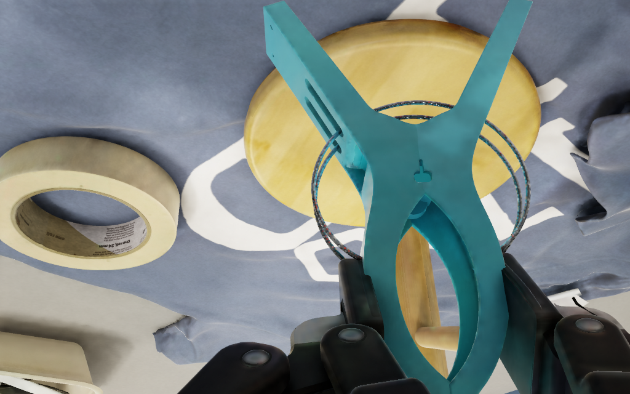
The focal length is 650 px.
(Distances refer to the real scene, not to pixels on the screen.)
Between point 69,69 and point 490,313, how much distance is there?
0.844ft

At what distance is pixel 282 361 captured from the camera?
0.12m

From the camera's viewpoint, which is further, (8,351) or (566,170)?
(8,351)

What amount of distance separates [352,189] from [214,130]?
9.0 centimetres

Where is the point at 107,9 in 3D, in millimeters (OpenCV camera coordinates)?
(-93, -84, 293)

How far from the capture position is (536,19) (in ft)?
1.02

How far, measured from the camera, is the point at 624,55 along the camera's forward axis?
1.089 ft

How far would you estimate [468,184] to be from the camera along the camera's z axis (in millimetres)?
165

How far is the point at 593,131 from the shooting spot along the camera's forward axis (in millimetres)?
339

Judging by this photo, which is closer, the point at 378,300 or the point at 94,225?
the point at 378,300

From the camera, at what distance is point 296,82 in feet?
0.64

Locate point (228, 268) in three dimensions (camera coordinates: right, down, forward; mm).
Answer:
(-66, 55, 498)

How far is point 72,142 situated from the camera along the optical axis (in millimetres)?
363

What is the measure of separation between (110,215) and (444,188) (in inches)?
12.52

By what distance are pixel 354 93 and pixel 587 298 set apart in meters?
0.45

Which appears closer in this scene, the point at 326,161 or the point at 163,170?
the point at 326,161

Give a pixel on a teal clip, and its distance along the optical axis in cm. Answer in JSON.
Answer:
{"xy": [404, 157], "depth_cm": 16.8}

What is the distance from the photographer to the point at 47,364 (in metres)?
0.57
